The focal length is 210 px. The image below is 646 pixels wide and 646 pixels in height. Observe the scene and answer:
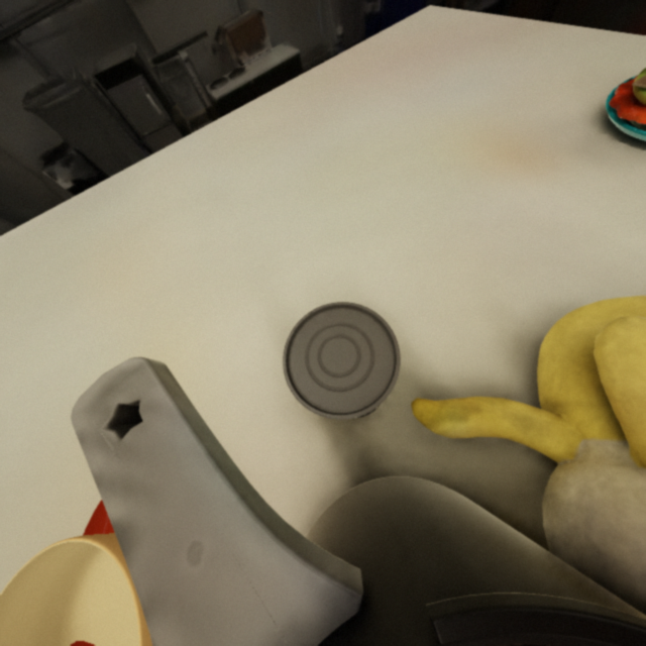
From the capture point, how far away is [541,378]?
0.096 meters

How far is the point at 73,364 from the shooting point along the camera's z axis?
0.607 ft

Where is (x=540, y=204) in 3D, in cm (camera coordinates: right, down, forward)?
(16.3, -8.9, 15.6)

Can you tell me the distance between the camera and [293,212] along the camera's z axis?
0.682 feet

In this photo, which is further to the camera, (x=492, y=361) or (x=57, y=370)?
(x=57, y=370)

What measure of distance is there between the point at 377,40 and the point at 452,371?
0.527 m

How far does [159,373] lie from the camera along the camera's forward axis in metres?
0.056

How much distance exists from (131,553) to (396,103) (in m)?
0.394

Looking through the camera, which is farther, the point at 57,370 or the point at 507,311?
the point at 57,370

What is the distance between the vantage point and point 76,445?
15.3cm

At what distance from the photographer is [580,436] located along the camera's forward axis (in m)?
0.074

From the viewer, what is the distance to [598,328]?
8.5 cm

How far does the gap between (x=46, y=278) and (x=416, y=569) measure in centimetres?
42.1

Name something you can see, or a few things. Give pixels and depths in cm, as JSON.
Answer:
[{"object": "small can", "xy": [334, 364], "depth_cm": 7.6}]

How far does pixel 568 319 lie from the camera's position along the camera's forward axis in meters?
0.096

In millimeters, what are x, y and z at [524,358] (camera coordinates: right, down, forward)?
(115, 20, 118)

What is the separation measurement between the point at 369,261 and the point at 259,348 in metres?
0.109

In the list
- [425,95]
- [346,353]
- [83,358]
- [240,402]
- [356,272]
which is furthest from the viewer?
[425,95]
